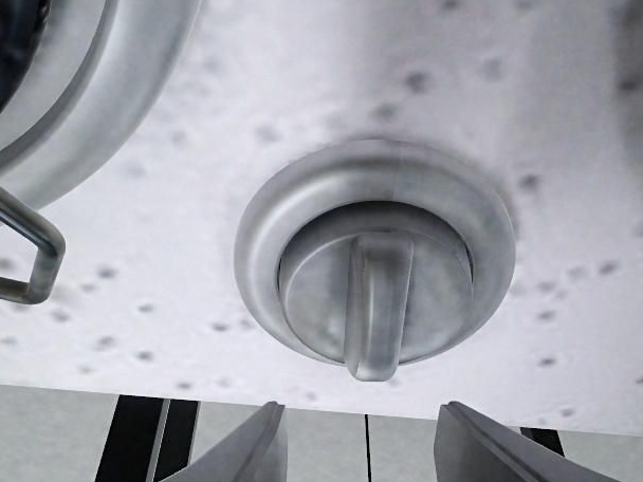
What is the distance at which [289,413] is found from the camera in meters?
1.116

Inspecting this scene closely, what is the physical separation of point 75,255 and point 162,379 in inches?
1.51

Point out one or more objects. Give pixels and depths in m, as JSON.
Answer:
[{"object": "silver metal pot", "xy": [47, 255], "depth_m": 0.081}]

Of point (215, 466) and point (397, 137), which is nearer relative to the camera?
point (215, 466)

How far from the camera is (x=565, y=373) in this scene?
163mm

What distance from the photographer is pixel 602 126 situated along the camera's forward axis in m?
0.124

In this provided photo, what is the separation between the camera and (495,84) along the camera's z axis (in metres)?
0.120

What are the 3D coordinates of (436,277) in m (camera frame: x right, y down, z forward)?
(0.020, 0.007, 0.130)

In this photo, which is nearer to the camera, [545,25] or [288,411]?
[545,25]

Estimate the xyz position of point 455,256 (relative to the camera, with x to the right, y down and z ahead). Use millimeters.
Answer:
(23, 3, 128)

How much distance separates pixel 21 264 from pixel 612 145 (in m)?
0.113

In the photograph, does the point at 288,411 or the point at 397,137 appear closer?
the point at 397,137

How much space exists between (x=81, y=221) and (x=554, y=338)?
10.0 centimetres

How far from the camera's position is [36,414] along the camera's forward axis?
1121 mm

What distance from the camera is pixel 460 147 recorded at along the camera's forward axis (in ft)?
0.417

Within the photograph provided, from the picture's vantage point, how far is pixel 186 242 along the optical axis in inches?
5.53

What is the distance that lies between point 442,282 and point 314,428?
1047mm

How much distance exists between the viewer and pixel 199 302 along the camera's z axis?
15.0 centimetres
